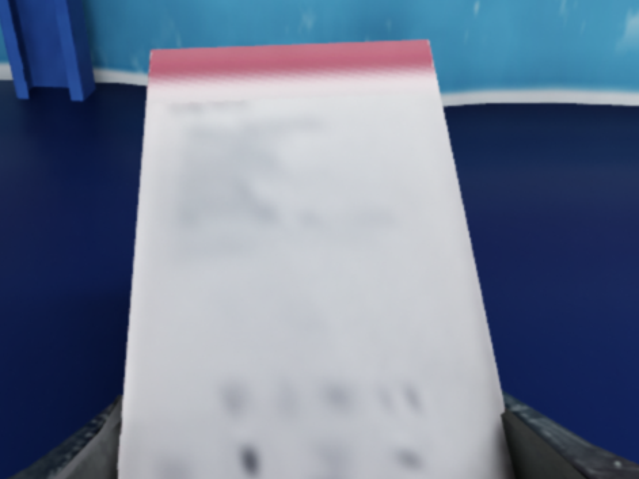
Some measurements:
Is the separation between the white box at [267, 339] and the camera under 0.3 meters? Return a boolean.
Answer:
True
Is the separation between the surface at [22, 124] and the camera under 0.9 meters? Return a boolean.
Answer:
True
Is the separation between the surface at [288, 170] and the camera under 0.3 meters? Return a boolean.
Answer:
True
Is the separation between the surface at [76, 33] and the camera under 0.63 meters? Return a boolean.
Answer:
True
Is the separation between the surface at [140, 472] and the camera under 0.2 meters? Return a boolean.
Answer:
True
Is the separation between the surface at [620, 254] and the camera under 0.7 meters? Return a boolean.
Answer:
True
camera to the surface at [356, 114] distance pls
In metres, please. Digits only.
Answer:
0.161
